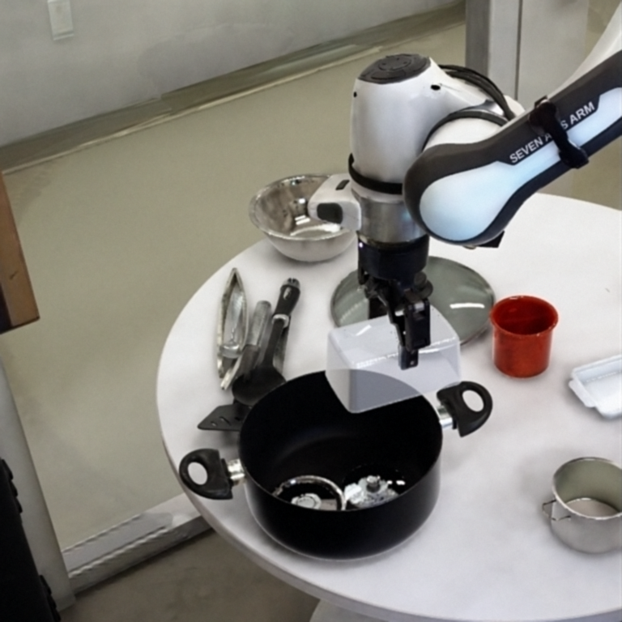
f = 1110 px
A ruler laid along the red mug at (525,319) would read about 0.12 m.
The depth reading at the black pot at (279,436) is 1.44 m.
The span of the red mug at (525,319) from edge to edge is 0.08 m.
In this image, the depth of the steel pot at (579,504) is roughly 1.35 m.
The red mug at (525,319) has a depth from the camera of 1.57 m.
